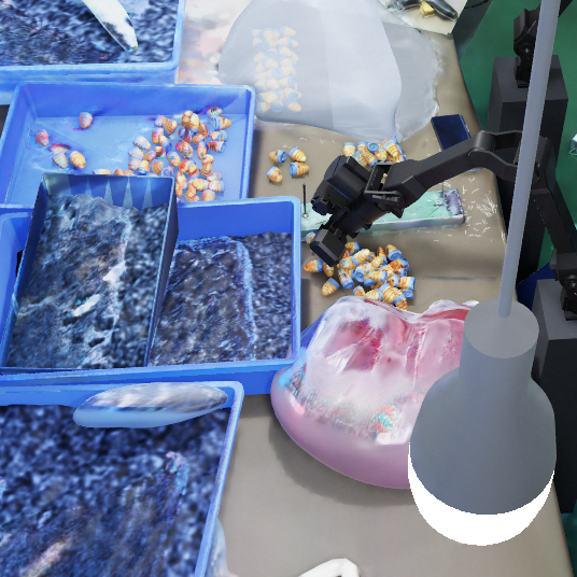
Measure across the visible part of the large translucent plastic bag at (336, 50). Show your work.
Real span ≈ 45.4 cm
Opposite edges: (230, 29), (436, 71)
Span in pixels = √((436 - 230)² + (71 - 29)²) = 210 px
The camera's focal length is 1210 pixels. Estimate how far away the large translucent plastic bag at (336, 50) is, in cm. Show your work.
Distance from the camera = focal length × real span / span in pixels = 1210 × 45.4 / 210 = 261.6 cm
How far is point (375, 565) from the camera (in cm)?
190.9
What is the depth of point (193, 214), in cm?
223.8
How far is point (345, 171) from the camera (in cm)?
209.9
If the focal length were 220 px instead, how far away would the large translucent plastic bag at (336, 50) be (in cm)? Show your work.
Distance from the camera = focal length × real span / span in pixels = 220 × 45.4 / 210 = 47.6 cm
